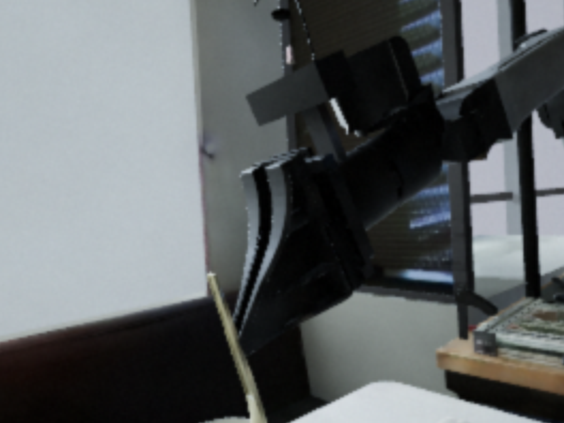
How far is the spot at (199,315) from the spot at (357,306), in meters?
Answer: 0.43 m
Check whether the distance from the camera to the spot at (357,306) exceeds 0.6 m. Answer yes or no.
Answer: yes
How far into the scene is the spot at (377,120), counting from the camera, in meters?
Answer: 0.35 m
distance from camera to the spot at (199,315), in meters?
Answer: 1.25 m
